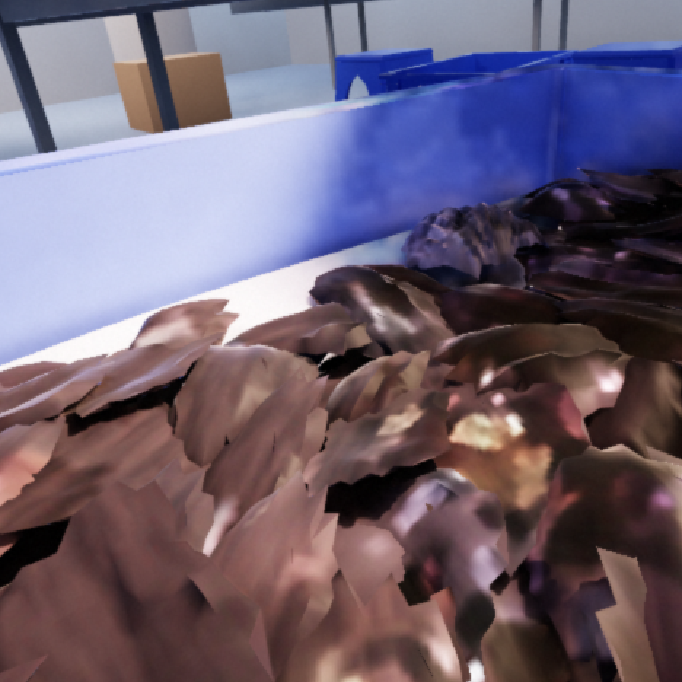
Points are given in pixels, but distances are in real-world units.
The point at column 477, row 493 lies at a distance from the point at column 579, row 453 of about 0.031 m.
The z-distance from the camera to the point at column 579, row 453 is 0.161 m.
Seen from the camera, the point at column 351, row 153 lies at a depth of 0.303 m.
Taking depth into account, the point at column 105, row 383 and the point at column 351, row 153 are 0.170 m apart.
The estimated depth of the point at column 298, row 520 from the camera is 0.160 m.
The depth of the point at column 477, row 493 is 0.161 m.
